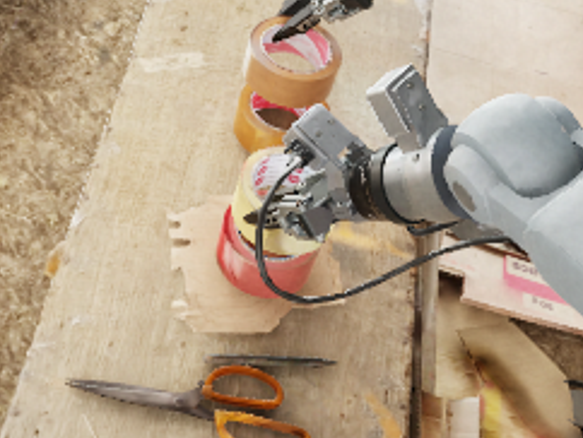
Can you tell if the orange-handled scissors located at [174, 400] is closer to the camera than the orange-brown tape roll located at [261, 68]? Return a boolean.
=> True
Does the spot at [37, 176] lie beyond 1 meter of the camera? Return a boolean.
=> True
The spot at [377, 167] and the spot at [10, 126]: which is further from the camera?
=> The spot at [10, 126].
